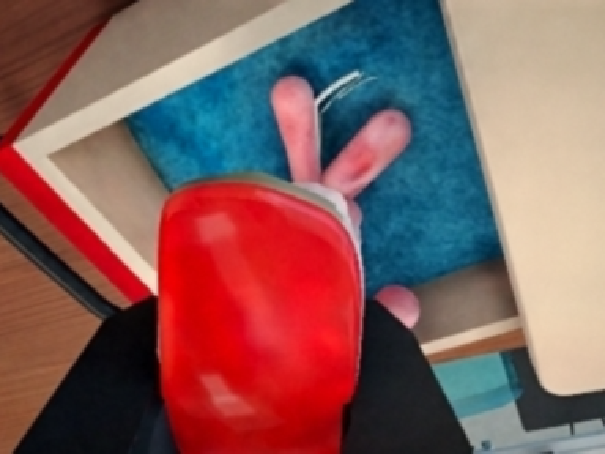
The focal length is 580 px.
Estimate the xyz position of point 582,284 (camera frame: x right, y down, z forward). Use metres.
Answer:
(0.066, 0.014, 0.136)

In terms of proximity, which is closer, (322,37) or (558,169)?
(558,169)

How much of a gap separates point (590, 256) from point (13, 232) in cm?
19.4

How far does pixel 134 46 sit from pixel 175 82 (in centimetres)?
3.4

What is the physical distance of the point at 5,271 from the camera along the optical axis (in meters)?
0.286

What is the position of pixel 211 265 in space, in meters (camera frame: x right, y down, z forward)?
(-0.011, 0.005, 0.073)

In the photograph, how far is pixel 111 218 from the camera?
153mm

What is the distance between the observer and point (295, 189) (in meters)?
0.076

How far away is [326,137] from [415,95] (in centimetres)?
3.1

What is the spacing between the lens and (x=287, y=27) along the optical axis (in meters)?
0.117

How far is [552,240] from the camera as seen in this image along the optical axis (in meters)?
0.128

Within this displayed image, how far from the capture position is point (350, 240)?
0.252 feet

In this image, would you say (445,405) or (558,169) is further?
(558,169)

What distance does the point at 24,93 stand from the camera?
0.224 meters

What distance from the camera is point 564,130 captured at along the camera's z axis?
11.1 cm

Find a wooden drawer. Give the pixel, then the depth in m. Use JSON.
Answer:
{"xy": [178, 41], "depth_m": 0.132}

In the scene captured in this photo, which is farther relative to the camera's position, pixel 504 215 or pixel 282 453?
pixel 504 215

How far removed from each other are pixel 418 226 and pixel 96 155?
9.6 centimetres

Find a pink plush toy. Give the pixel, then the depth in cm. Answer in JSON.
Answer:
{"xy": [295, 111], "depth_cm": 15.4}
